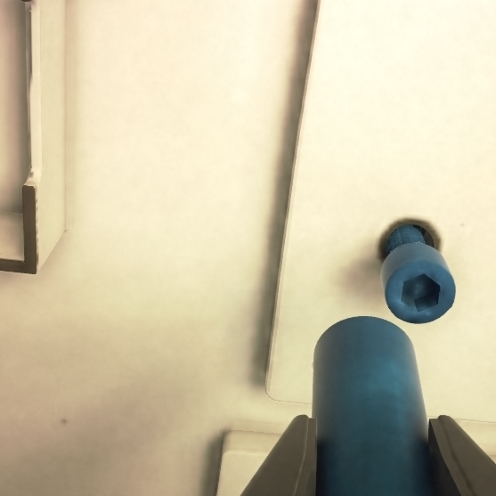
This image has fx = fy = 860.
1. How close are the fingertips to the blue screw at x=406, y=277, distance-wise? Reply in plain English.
Measured at the fingertips, my distance to the blue screw at x=406, y=277 is 45 millimetres.
